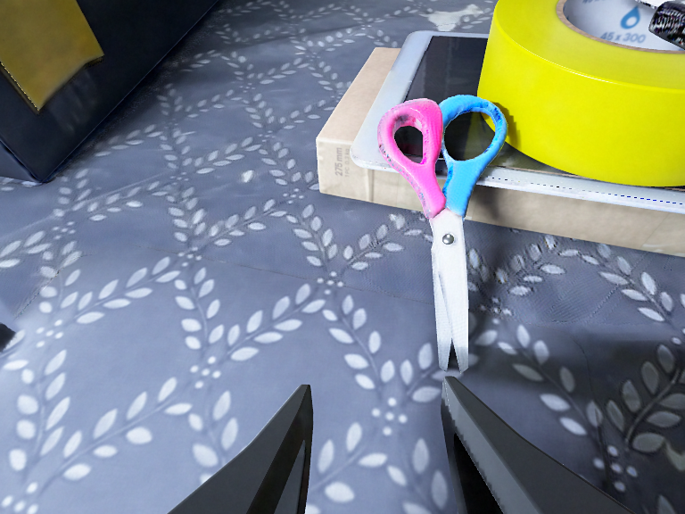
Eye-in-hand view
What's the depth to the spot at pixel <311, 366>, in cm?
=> 16.9
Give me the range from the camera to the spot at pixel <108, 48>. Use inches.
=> 11.2
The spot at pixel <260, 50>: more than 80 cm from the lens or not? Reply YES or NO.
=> NO.
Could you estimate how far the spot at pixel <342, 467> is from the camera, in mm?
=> 142
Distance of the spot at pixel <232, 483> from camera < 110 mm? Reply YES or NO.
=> YES.
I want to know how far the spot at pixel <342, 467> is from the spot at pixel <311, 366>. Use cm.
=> 4.3
